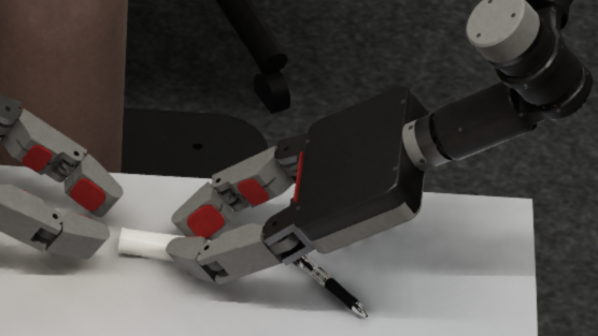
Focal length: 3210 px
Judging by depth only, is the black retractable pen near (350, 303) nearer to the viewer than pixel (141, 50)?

yes

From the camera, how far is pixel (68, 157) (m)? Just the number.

3.02

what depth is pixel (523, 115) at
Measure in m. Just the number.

2.85

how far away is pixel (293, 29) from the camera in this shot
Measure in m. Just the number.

4.23

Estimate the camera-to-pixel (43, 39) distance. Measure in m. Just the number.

3.23

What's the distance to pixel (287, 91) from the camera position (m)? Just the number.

4.10

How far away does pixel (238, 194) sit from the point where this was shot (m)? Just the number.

3.04

